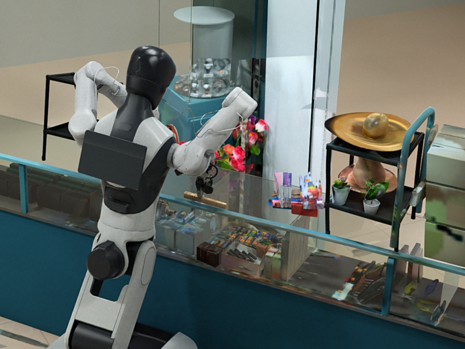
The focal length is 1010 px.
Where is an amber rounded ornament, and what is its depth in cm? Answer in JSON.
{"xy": [378, 127], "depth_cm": 391.7}
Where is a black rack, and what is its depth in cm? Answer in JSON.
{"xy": [69, 76], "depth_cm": 454.5}
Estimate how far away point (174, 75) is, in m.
4.000
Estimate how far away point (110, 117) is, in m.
3.959
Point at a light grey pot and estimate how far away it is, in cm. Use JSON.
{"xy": [338, 192], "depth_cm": 399.4}
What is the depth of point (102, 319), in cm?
405.0
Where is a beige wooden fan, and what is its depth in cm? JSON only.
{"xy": [215, 203], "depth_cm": 426.6}
